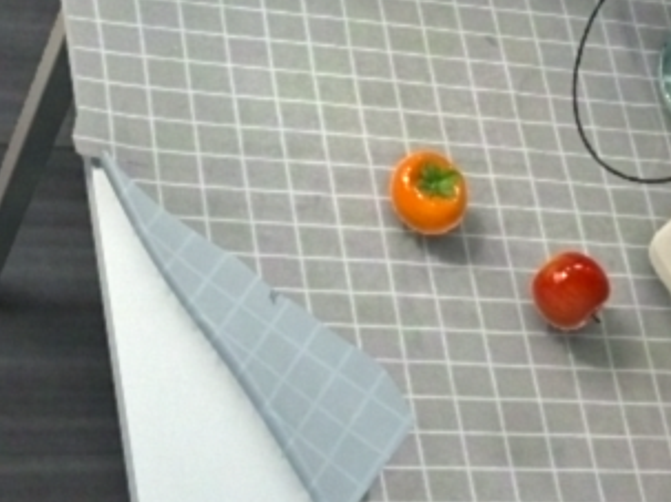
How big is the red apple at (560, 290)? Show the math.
Real size ~ 8.1 cm
Opposite edges: (532, 290), (611, 290)
Size in the image = 611 - 532 = 79 px
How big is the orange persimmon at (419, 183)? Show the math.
Real size ~ 8.6 cm
Opposite edges: (399, 163), (458, 222)
Size in the image = sqrt((458 - 399)**2 + (222 - 163)**2) = 83 px
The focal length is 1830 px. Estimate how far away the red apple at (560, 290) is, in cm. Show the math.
Distance = focal length * real size / size in the image = 1830 * 8.1 / 79 = 187.6 cm
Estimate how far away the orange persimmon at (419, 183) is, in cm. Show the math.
Distance = focal length * real size / size in the image = 1830 * 8.6 / 83 = 189.6 cm
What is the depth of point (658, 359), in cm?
195.9
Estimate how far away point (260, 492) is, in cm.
172.1
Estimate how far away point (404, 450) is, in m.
1.80
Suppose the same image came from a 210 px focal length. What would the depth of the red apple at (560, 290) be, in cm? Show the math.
Distance = focal length * real size / size in the image = 210 * 8.1 / 79 = 21.5 cm
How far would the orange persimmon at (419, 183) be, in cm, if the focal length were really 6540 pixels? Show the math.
Distance = focal length * real size / size in the image = 6540 * 8.6 / 83 = 677.6 cm
